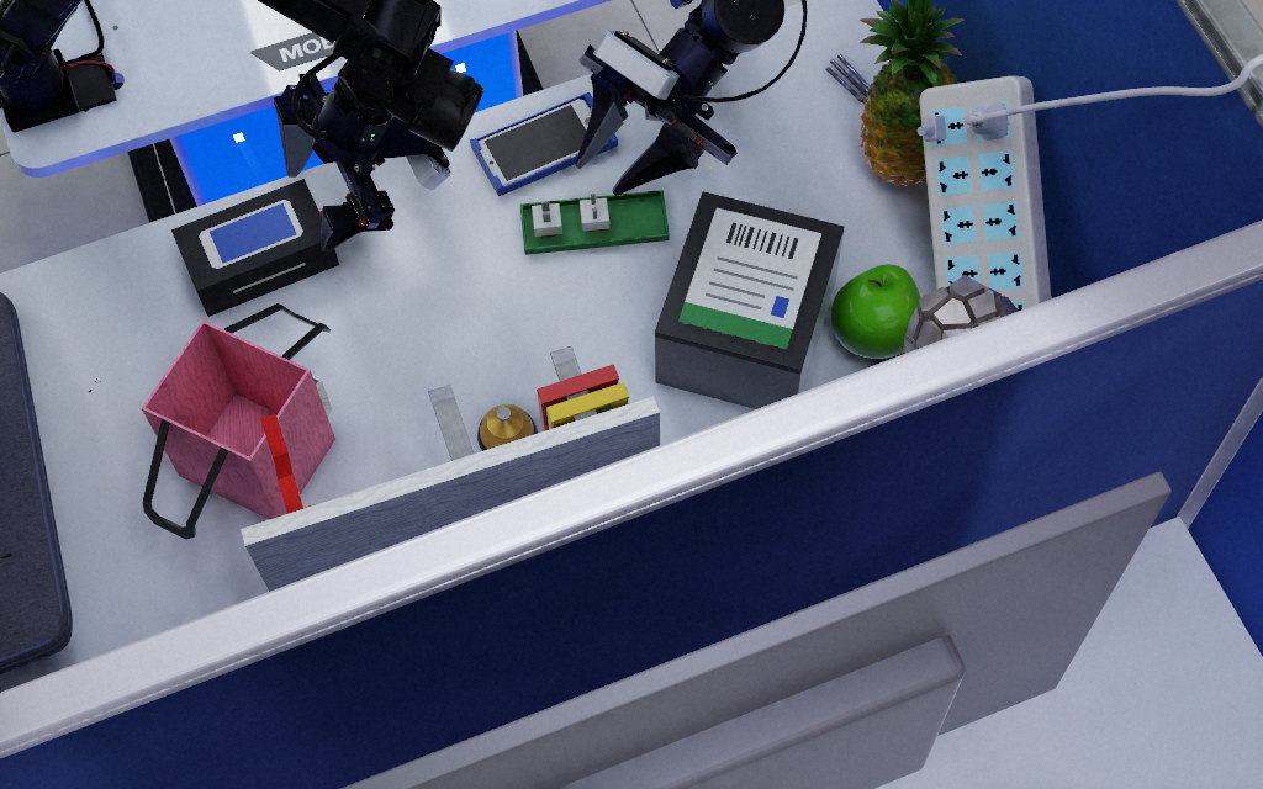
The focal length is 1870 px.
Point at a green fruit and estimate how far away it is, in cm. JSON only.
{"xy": [873, 307], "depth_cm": 163.5}
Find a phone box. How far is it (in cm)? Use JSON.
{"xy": [230, 277], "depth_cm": 168.8}
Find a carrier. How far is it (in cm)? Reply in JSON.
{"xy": [221, 400], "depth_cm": 166.2}
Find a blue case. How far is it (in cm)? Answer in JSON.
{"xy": [561, 165], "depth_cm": 178.4}
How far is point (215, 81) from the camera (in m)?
1.850
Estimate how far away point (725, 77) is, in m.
1.838
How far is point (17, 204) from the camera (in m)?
2.656
